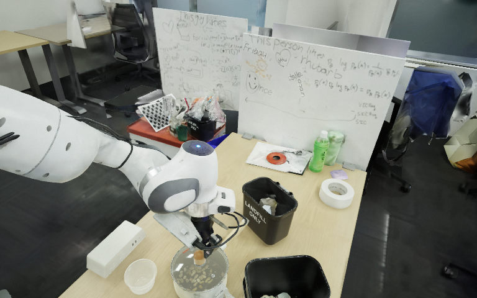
Give your best guess for how wide the translucent plastic cup at x=145, y=275 is.
[A] 18 centimetres
[B] 9 centimetres
=> [B] 9 centimetres
At what distance from the camera does the translucent plastic cup at x=145, y=275 appear?
[A] 151 centimetres
[B] 91 centimetres
=> [B] 91 centimetres
Estimate the real-world distance between the stacked bin at x=264, y=279 and the green bottle at x=318, y=144.
[A] 70 centimetres
[B] 34 centimetres
=> [A] 70 centimetres
Estimate depth: the white paper sheet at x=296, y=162.
[A] 30 centimetres
[B] 317 centimetres
[C] 66 centimetres
[D] 145 centimetres
=> [D] 145 centimetres
